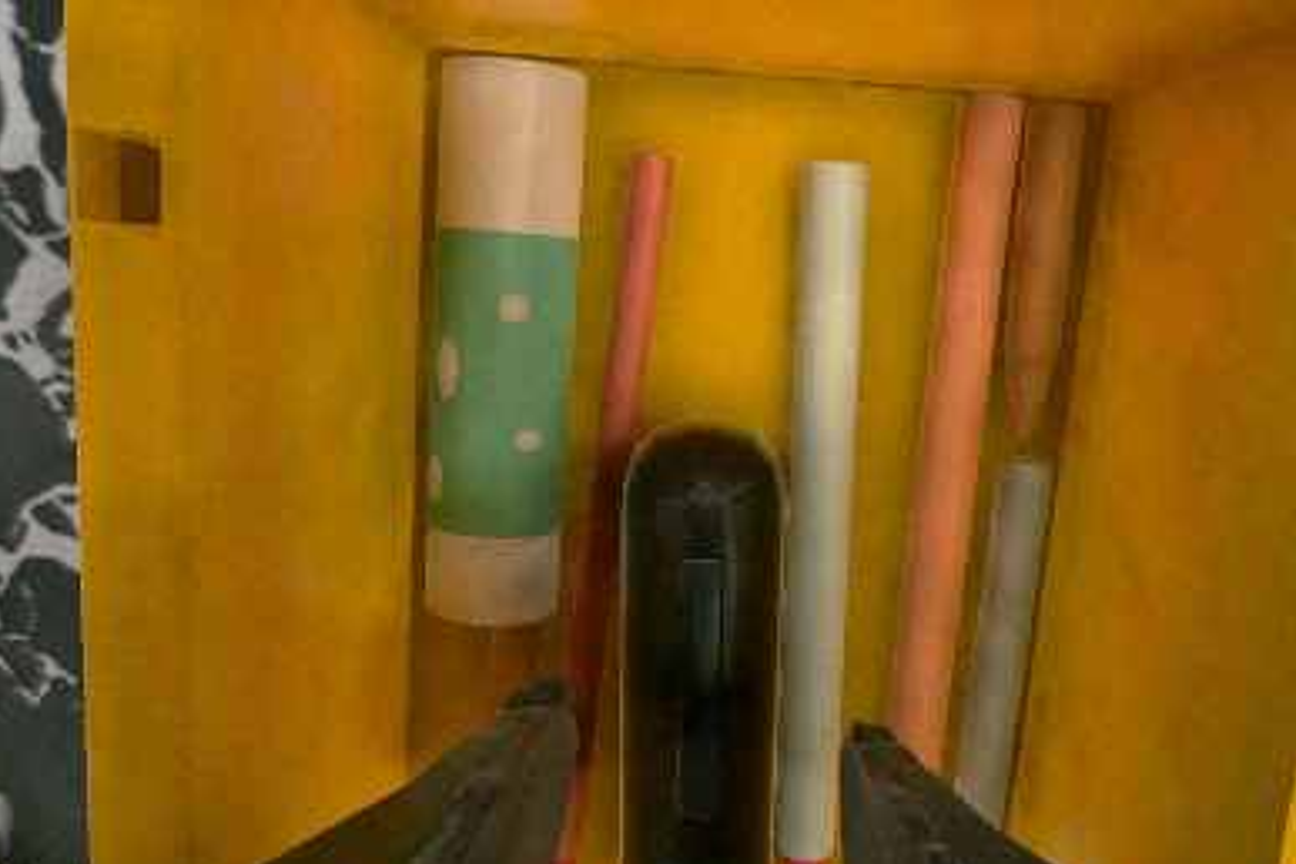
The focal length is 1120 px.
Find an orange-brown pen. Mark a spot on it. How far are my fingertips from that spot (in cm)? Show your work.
Where the fingertips would meet: at (707, 703), depth: about 13.8 cm
Orange-brown pen: at (1029, 370), depth: about 16.5 cm
Ahead = object depth - fingertip depth = 16.5 - 13.8 = 2.7 cm
Right of the fingertips: about 4.7 cm
Down from the fingertips: about -4.4 cm
Total distance = sqrt(ahead^2 + right^2 + down^2) = sqrt(2.7^2 + 4.7^2 + (-4.4)^2) = 7.0 cm
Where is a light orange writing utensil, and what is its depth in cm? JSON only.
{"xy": [929, 614], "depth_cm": 17.0}
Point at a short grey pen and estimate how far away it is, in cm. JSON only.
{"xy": [1009, 611], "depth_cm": 17.1}
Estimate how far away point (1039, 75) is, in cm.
14.9
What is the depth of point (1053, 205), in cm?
16.0
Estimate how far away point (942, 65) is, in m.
0.15
